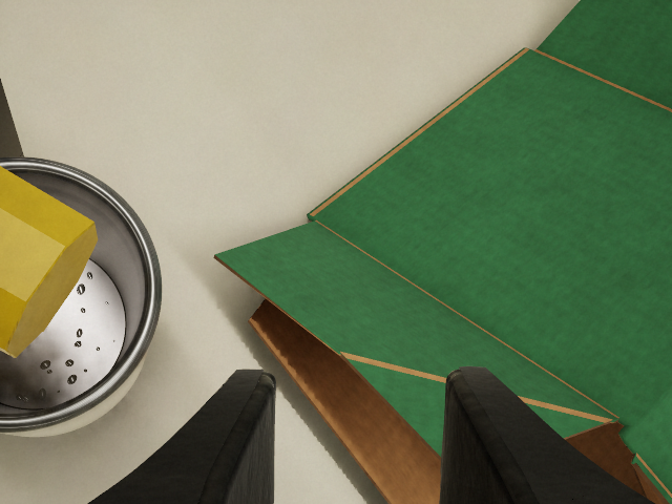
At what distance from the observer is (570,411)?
226 mm

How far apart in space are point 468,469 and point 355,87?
0.814 ft

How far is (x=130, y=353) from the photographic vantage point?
8.01 inches

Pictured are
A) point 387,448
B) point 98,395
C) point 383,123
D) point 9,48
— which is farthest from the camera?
point 383,123

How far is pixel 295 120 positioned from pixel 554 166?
103 mm

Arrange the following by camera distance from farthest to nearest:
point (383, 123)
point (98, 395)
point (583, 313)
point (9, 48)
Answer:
point (383, 123) > point (9, 48) > point (583, 313) > point (98, 395)

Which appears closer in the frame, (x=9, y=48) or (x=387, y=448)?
(x=387, y=448)

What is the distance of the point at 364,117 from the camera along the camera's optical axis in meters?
0.328

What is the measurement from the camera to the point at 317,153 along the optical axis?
1.046ft

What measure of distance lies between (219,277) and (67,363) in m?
0.064

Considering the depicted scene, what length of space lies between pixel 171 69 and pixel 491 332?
15.9cm

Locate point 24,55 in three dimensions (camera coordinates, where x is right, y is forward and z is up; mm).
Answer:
(-116, 297, 73)

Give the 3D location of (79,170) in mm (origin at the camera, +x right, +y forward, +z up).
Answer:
(-68, 211, 22)

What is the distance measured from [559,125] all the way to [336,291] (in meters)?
0.124

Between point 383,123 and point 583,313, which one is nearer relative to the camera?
point 583,313

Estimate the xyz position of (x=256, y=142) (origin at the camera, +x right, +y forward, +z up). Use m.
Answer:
(-0.031, 0.313, 0.043)

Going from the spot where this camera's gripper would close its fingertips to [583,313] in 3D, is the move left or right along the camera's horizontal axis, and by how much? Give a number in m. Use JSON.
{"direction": "right", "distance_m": 0.075}

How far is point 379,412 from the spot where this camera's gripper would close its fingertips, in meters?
0.161

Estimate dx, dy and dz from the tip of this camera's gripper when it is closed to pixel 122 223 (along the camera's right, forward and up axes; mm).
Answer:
(-61, 90, 35)

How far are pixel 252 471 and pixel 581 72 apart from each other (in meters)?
0.279

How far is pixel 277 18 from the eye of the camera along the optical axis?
32.8cm

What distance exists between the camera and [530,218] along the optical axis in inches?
11.24

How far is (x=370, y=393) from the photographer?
28.2cm

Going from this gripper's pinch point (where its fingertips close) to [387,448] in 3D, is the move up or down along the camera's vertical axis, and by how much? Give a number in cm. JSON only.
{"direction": "down", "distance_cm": 4.1}

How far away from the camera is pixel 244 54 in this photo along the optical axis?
32.1 cm

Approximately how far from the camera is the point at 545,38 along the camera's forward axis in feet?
1.186
